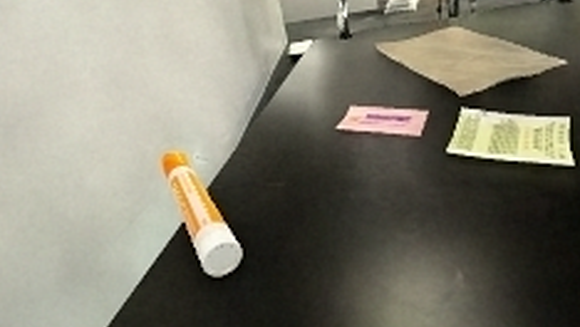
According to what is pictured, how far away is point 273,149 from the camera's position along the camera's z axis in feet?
0.892

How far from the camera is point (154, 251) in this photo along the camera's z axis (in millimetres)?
1347

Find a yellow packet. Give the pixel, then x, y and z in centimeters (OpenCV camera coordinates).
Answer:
(506,132), at (13.7, -2.0, 21.4)

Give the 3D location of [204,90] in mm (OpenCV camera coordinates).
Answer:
(-392, -377, 1838)

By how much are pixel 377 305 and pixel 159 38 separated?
60.36 inches

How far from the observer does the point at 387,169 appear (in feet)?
0.719

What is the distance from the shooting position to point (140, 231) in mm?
1275

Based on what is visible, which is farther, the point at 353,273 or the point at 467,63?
the point at 467,63

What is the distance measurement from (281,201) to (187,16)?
1.726 meters

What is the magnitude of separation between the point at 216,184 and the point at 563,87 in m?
0.260

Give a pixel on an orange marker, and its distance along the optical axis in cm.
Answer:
[209,239], 17.8 cm

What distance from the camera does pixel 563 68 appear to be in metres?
0.274

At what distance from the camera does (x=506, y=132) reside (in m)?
0.214

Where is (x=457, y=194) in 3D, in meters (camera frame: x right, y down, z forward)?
(0.090, 0.015, 0.187)

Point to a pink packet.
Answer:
(412, 117)

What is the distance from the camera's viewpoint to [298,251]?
0.602ft

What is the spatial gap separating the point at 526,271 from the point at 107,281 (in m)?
1.171

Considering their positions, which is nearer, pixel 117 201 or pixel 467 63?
pixel 467 63

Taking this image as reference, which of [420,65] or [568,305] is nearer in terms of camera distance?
[568,305]

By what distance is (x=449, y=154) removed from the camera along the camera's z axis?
21.6 centimetres
